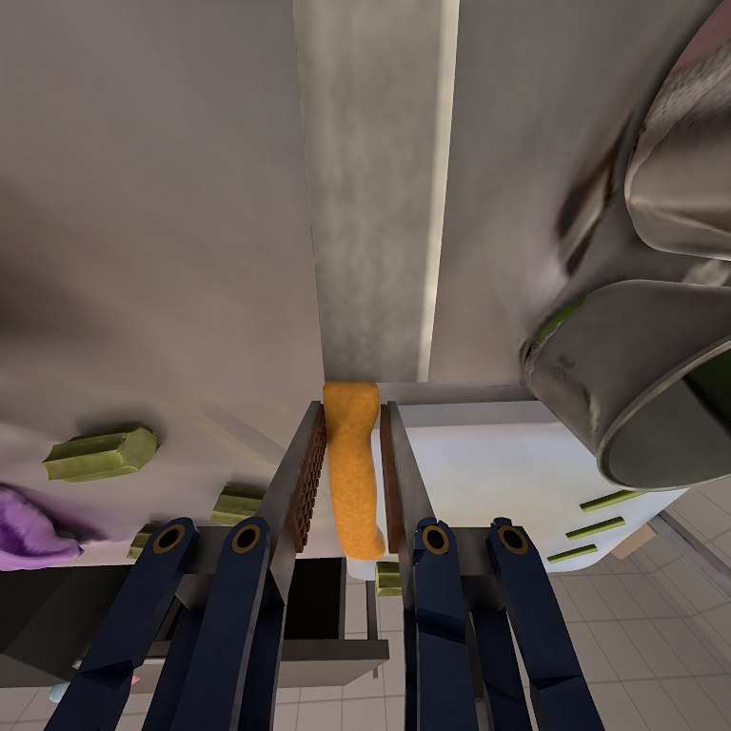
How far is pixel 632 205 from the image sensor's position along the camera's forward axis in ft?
0.40

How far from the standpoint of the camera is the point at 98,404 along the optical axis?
0.20m

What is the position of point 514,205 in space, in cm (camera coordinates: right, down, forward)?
(9.0, -9.6, 13.3)

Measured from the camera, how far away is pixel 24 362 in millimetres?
172

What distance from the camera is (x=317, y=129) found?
64mm

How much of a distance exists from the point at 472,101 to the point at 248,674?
0.23 m

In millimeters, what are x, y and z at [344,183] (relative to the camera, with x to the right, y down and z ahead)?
(-7, -57, 70)

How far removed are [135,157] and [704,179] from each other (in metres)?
0.27

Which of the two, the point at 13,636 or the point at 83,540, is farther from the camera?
the point at 13,636

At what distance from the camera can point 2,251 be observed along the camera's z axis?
135 mm

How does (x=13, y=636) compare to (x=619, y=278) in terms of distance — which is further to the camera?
(x=13, y=636)

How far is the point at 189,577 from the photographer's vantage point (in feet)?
0.17

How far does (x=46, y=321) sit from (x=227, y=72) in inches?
7.90

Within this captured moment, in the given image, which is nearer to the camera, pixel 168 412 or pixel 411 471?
pixel 411 471

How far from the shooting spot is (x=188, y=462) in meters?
0.24

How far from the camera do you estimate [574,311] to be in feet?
0.50

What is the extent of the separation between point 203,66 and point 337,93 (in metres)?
0.10

